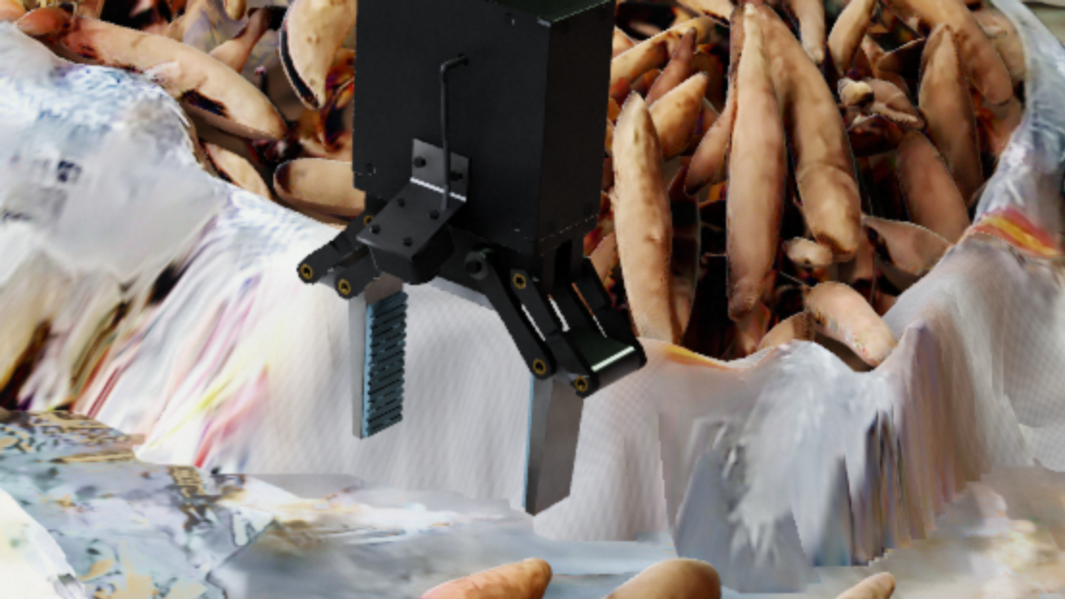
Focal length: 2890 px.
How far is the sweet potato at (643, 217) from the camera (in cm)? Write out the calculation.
Real size ≈ 2.7 cm
Edge pixels: (614, 218), (671, 217)
Size in pixels = √((671 - 614)² + (218 - 217)²) = 57 px
Depth = focal length · real size / size in pixels = 2890 · 2.7 / 57 = 136.9 cm
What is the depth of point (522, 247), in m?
1.087
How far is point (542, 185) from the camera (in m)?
1.072
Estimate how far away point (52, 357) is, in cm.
138.2
